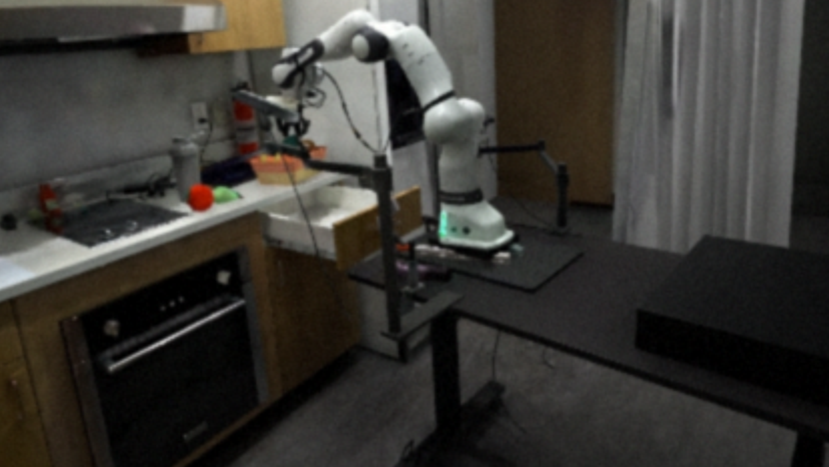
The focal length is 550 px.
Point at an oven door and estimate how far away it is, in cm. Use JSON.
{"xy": [185, 389], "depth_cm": 169.9}
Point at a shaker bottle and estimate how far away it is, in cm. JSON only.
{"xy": [181, 165], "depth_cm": 185.6}
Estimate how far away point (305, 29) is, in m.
2.291
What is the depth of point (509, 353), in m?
2.426
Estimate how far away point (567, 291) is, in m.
1.353
